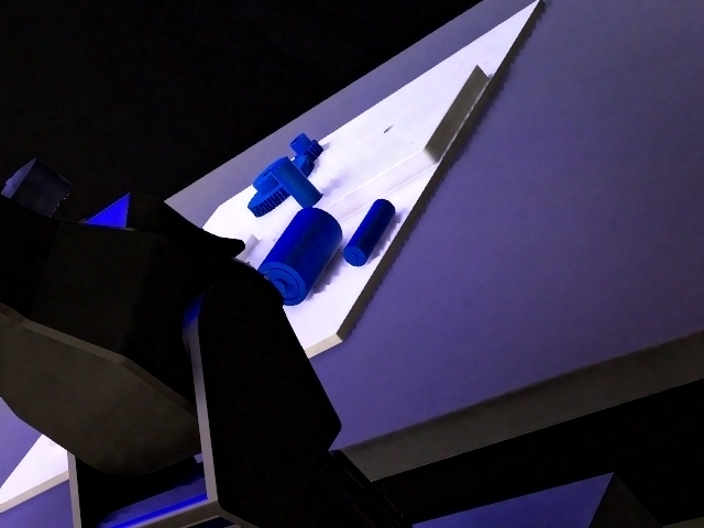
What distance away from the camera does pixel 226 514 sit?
1.384 feet

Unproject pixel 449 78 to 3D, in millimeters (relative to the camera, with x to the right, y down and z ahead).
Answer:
(70, -134, 1062)

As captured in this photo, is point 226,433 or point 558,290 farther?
point 558,290

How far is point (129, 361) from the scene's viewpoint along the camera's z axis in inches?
16.70

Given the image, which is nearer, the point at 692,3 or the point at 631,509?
the point at 631,509

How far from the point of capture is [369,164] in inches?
38.09

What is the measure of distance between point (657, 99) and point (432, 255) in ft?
0.478

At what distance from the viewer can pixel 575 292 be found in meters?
0.619

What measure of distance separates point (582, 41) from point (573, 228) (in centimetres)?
26.9

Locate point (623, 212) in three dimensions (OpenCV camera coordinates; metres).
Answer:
(0.120, -0.023, 0.650)

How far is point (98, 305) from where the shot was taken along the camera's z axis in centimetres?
43.0

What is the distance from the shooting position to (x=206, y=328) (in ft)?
1.430

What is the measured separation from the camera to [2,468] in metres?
1.131

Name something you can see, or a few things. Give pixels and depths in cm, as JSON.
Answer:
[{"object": "blue peg", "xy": [307, 191], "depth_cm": 98.5}, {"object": "thin blue cylinder", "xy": [361, 241], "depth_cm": 84.4}, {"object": "small blue gear", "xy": [300, 144], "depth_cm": 116.9}, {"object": "large blue cylinder", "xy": [310, 224], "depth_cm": 89.2}]

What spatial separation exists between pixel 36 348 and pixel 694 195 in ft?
0.983

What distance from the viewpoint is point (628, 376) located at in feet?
1.838

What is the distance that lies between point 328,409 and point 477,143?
0.468 m

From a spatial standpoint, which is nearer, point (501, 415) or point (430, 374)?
point (501, 415)
